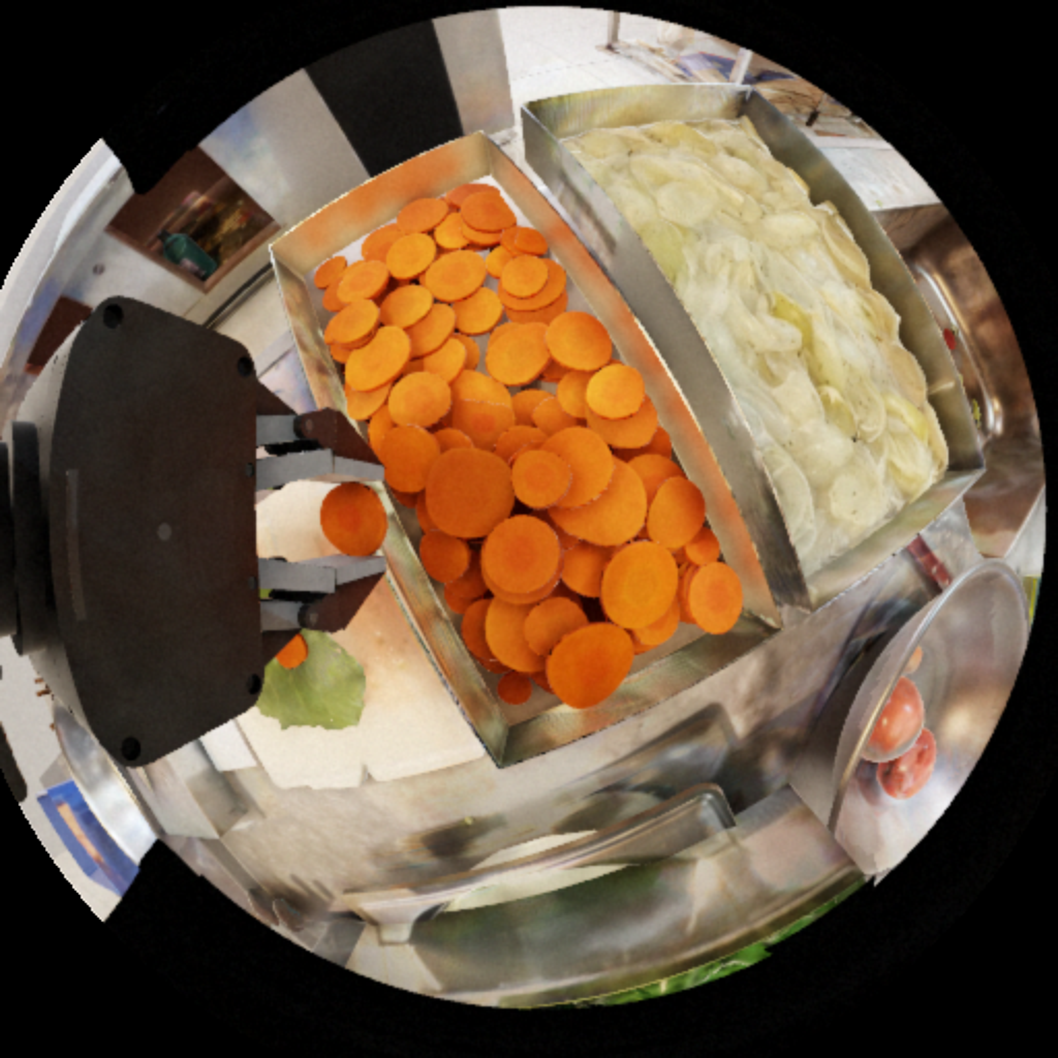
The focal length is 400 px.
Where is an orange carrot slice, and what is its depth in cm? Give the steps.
Position in the image: (525, 554)
Edge pixels: (521, 515), (521, 593)
Apparent size = 593 − 515 = 78 px
Real size ≈ 3.7 cm
Distance = focal length × real size ÷ apparent size = 400 × 3.7 ÷ 78 = 19.0 cm
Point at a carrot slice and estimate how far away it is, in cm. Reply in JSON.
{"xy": [356, 525], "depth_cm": 15.7}
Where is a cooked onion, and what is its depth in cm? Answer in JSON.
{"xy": [798, 329], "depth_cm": 18.6}
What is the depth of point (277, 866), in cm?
25.7
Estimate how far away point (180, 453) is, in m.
0.05
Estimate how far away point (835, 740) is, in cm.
21.6
